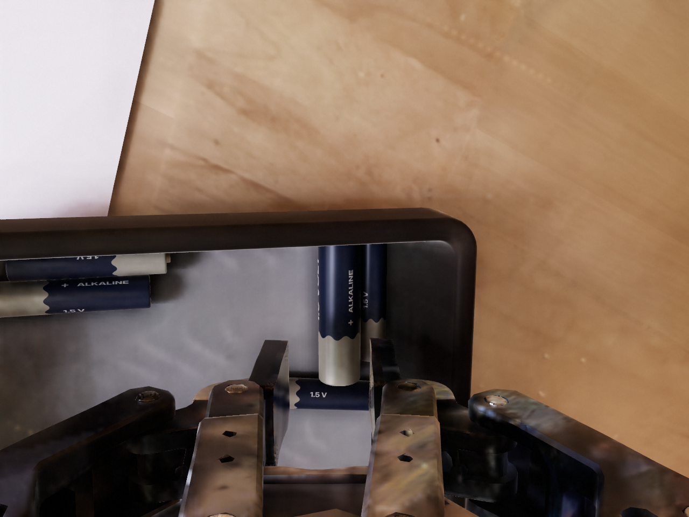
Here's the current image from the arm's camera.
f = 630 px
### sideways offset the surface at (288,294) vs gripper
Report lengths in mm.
14 mm left.

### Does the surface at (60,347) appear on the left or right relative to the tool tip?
Hmm, left.

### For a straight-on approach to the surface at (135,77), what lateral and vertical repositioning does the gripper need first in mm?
Correction is 57 mm left and 85 mm up.

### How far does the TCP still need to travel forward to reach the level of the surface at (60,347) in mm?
7 mm in the pointing direction.

